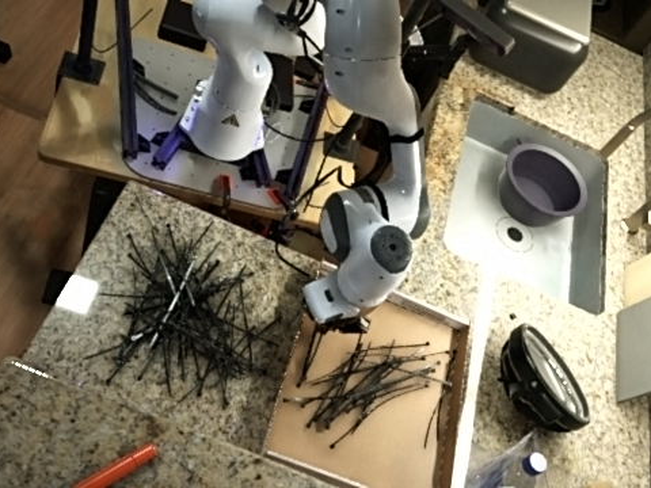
**Question:** please estimate depth for the glass pot lid @ [556, 387]
A rough figure will do.
**Answer:** It's about 1.5 meters away.

**Question:** How far does the black plastic straps @ [181, 290] lie from the point of view of this shot? A rough figure will do.
**Answer:** Around 1.3 meters.

**Question:** How far off is the black plastic straps @ [181, 290] from the point at [34, 330]? A rough figure will do.
**Answer:** Straight line: 1.0 meters.

**Question:** Check whether the distance from the camera to the point at [495, 179] exceeds 2.9 meters. (Y/N)
**Answer:** N

**Question:** Where along the depth axis is the point at [388, 138], counting from the camera? A rough figure will do.
**Answer:** Roughly 1.1 meters.

**Question:** I'd like the distance from the camera to the point at [640, 326]. A rough figure will do.
**Answer:** The point at [640, 326] sits about 1.6 meters away.

**Question:** what depth is the point at [612, 208] at
A rough figure will do.
**Answer:** I'd estimate 1.9 meters.

